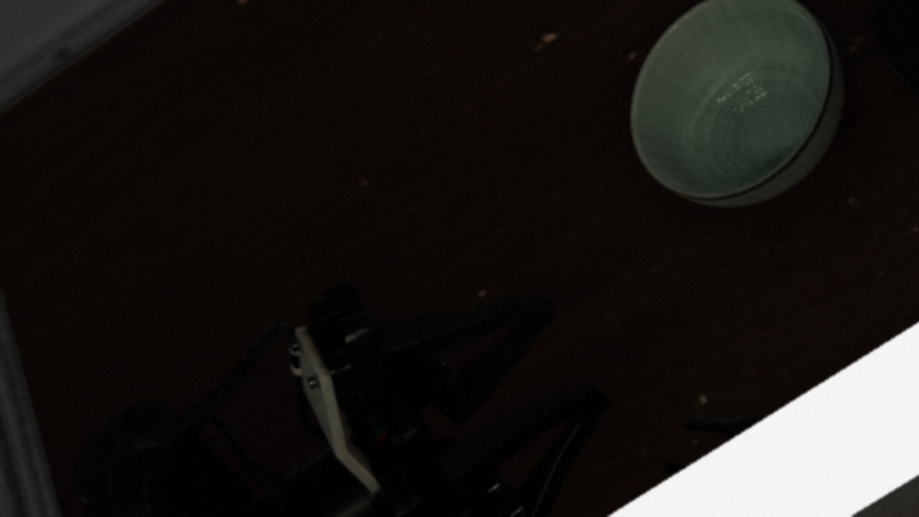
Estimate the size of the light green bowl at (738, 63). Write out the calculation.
Physical span ≈ 10.9 cm
Edges: (657, 181), (818, 20)
Apparent span = sqrt((818 - 657)^2 + (181 - 20)^2) = 228 px
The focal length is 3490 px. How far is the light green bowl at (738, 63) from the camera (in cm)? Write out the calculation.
Depth = focal length * physical span / apparent span = 3490 * 10.9 / 228 = 166.8 cm
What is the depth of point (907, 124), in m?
1.69
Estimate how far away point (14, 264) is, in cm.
197.9
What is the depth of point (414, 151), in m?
1.85
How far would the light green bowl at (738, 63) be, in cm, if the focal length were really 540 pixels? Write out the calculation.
Depth = focal length * physical span / apparent span = 540 * 10.9 / 228 = 25.8 cm
